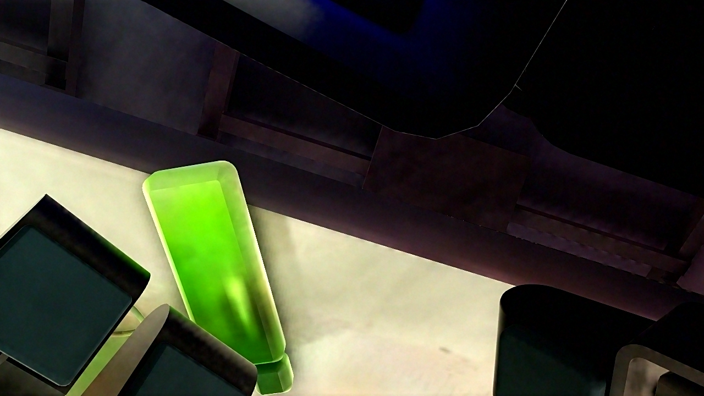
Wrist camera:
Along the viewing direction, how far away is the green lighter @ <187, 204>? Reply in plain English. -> The depth is 5.3 in.
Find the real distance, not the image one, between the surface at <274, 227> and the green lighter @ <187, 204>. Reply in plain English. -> Best guess: 1.1 in.
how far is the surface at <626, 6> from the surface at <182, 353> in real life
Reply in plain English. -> It's about 20.1 in.
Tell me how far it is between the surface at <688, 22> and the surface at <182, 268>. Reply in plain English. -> 20.5 in
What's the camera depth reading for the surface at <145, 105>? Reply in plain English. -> That's 35.2 in.
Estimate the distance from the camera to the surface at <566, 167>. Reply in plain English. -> It's 36.6 in away.
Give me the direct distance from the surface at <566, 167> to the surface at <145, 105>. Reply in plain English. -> approx 31.2 in
